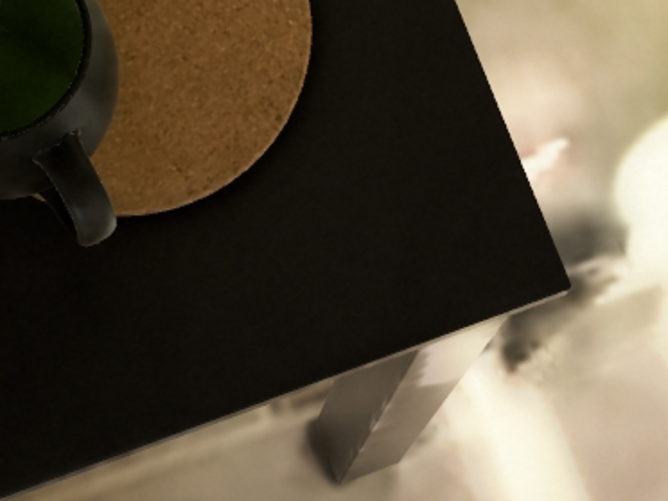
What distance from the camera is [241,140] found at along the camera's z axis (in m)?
1.226

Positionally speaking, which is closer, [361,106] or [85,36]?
[85,36]

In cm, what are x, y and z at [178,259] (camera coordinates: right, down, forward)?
(-7.4, 0.4, 122.3)

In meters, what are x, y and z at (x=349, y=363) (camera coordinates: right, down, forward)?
(0.007, 0.053, 1.218)

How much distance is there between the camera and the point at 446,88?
4.096 ft

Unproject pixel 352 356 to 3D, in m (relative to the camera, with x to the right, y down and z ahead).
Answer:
(0.009, 0.050, 1.219)

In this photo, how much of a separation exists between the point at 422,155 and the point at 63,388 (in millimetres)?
205

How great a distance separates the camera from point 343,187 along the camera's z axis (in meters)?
1.235

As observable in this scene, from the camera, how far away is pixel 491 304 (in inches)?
48.36

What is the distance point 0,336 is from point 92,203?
160mm

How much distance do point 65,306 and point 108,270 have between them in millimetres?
27

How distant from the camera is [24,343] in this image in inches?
47.63

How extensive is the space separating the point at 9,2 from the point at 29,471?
218 mm

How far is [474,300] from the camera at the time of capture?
122.8 cm

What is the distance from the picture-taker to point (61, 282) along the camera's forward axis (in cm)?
121.7

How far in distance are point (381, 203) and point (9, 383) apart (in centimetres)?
19.6

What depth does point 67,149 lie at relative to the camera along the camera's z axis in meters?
1.071

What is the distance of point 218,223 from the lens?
1228 millimetres

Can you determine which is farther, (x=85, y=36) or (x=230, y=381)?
(x=230, y=381)

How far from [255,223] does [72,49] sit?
13.2cm
